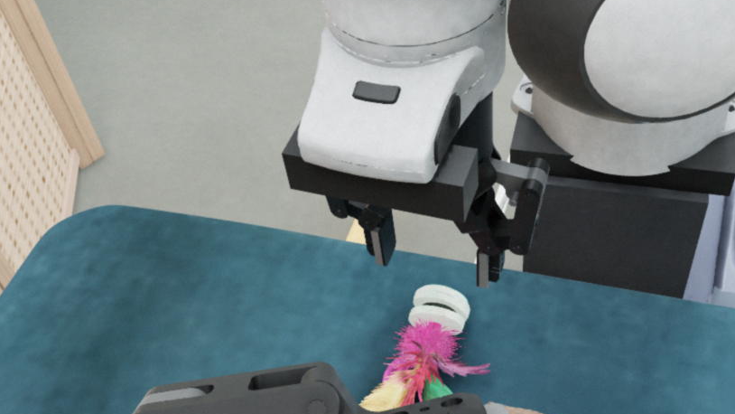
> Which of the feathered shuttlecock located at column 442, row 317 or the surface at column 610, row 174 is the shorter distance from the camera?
The feathered shuttlecock located at column 442, row 317.
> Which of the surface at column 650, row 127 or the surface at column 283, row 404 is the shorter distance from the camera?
The surface at column 283, row 404.
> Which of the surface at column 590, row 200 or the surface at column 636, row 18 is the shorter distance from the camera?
The surface at column 636, row 18.
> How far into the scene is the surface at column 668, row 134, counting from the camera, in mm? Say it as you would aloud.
Six hundred fifty-nine millimetres.
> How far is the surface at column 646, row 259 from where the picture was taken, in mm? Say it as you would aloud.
Seven hundred forty-six millimetres.
